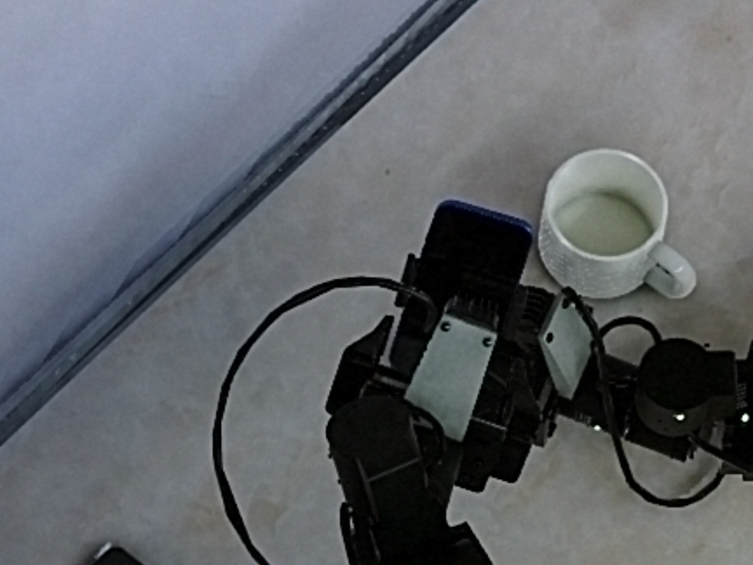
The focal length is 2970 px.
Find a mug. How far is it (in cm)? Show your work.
Position in the image: (624, 210)
Edge pixels: (617, 150), (617, 296)
Size in the image = 296 - 150 = 146 px
True size ≈ 12.1 cm
Depth = focal length * true size / size in the image = 2970 * 12.1 / 146 = 246.1 cm
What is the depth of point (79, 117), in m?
2.148
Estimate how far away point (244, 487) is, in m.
2.359
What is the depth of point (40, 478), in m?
2.375
